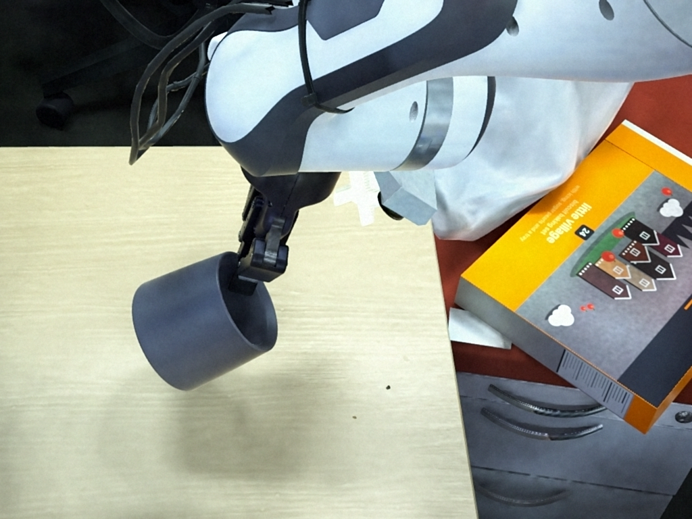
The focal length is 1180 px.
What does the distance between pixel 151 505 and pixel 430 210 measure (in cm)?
33.2

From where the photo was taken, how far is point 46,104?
7.186 ft

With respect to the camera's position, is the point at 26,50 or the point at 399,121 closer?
the point at 399,121

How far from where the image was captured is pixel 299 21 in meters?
0.631

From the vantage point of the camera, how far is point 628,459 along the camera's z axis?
1.424 m

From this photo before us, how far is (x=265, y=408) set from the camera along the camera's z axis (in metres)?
1.011

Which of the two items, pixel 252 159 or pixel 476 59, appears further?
pixel 252 159

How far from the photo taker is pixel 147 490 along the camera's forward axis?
954 mm

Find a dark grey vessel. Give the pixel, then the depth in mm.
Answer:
[188, 305], 912 mm

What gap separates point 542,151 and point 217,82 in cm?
70.0

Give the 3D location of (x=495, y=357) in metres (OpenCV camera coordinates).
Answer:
(0.164, 0.107, 1.294)

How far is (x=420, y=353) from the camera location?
105.9 cm

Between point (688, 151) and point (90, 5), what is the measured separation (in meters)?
1.415

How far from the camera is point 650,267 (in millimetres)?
1323

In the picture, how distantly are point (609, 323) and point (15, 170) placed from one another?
0.635 m

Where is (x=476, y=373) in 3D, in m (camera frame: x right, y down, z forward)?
(0.145, 0.127, 1.319)

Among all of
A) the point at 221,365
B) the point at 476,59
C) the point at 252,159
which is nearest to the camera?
the point at 476,59

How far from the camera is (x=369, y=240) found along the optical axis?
3.734ft
